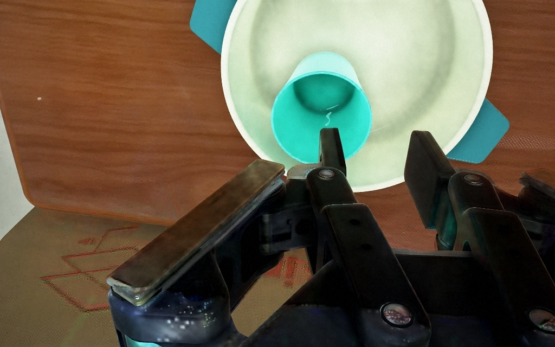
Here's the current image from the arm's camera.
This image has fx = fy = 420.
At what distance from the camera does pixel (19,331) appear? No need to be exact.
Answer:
29 centimeters
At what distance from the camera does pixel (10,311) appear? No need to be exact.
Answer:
31 centimeters
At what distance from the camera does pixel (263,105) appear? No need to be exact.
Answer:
25 centimeters
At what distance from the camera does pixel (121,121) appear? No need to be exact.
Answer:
29 centimeters
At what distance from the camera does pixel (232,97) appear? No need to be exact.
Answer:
21 centimeters
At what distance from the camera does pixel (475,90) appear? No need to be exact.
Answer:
20 centimeters
